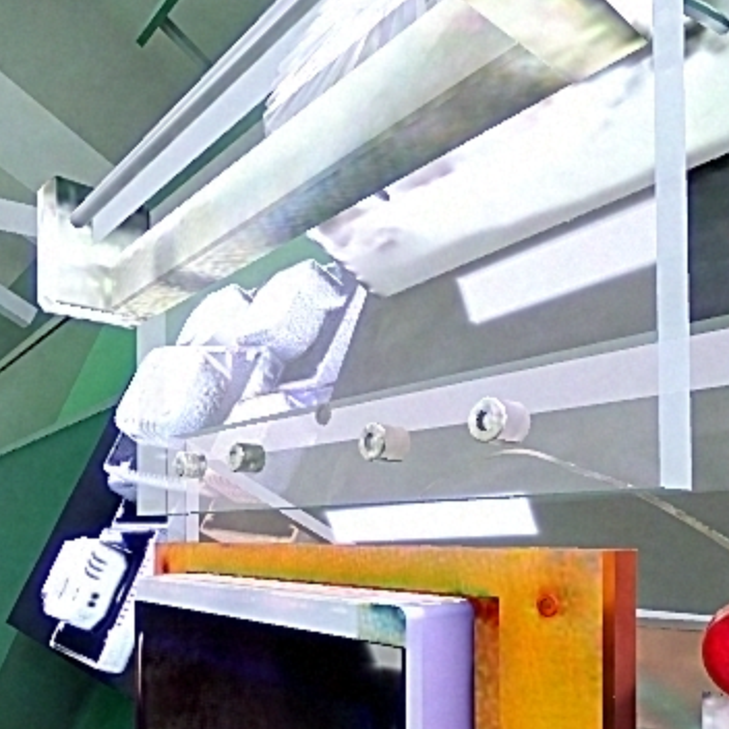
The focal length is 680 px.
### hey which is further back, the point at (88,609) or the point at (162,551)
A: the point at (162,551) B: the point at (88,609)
B

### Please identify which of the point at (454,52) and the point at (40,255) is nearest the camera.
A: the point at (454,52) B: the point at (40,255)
A

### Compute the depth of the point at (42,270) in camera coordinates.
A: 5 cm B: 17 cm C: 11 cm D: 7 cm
B

